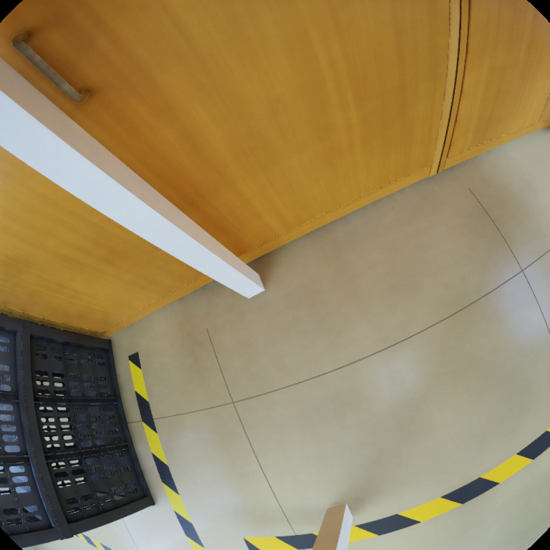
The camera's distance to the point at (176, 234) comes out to 28.5 cm.
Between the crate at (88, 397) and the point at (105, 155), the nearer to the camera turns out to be the point at (105, 155).
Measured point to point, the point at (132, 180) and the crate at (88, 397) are 56.9 cm apart.
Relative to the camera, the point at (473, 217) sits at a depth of 41.6 cm.
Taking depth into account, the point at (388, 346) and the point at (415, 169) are 35.1 cm apart.
